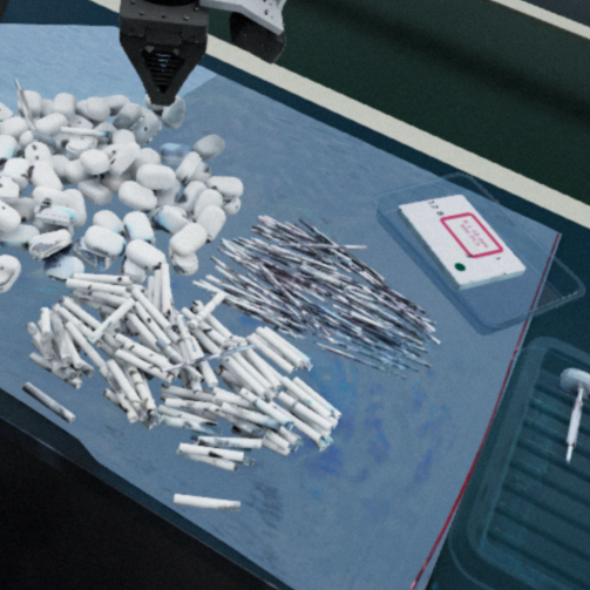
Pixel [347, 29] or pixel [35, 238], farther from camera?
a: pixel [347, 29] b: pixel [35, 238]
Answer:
a
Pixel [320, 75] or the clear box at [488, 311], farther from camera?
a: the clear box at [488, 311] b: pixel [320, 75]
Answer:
b
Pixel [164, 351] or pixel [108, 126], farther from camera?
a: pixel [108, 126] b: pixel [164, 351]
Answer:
a
